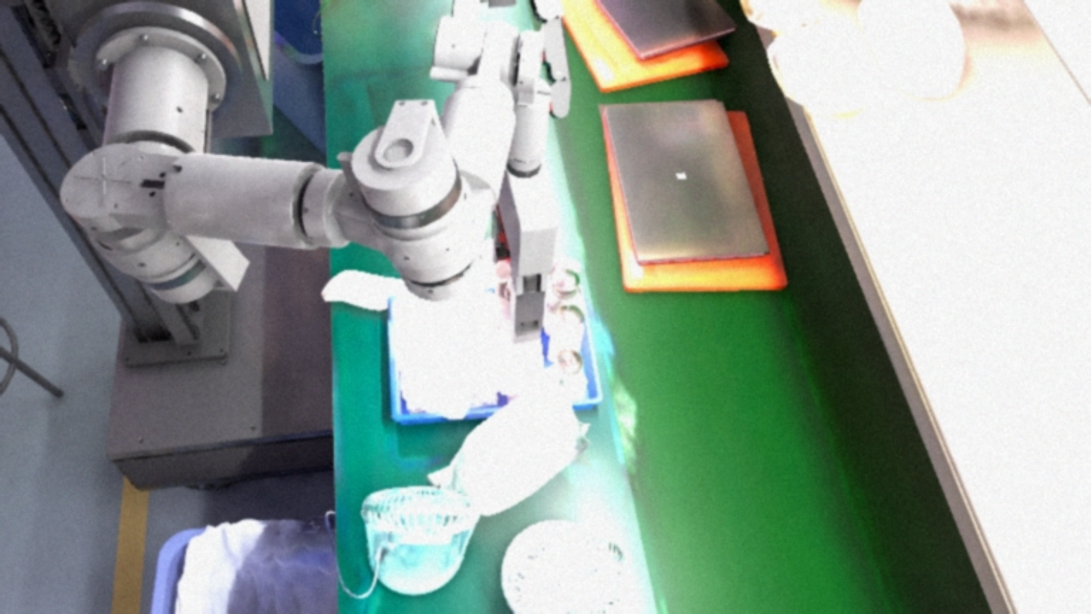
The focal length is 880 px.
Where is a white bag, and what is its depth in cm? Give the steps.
Position in the image: (532, 424)
Endpoints: (486, 419), (539, 487)
Size in pixels = sqrt((539 - 486)^2 + (487 - 419)^2) = 86 px
Real size ≈ 11.7 cm
Distance = focal length * real size / size in pixels = 880 * 11.7 / 86 = 119.7 cm
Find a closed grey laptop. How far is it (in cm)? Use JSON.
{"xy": [665, 196], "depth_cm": 148.8}
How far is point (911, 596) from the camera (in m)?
1.184
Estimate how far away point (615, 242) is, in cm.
147.2
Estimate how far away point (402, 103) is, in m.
0.688
